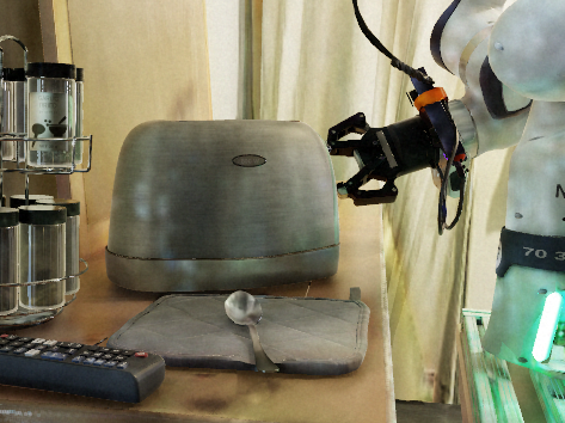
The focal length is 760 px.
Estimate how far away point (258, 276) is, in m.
0.828
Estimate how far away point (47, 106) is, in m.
0.665
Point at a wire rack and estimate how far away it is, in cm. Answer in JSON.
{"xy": [34, 318], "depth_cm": 71.2}
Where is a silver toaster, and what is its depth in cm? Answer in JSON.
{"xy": [161, 213], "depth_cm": 80.2}
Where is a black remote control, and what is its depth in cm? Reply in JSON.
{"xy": [96, 361], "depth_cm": 52.4}
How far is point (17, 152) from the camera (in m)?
0.692
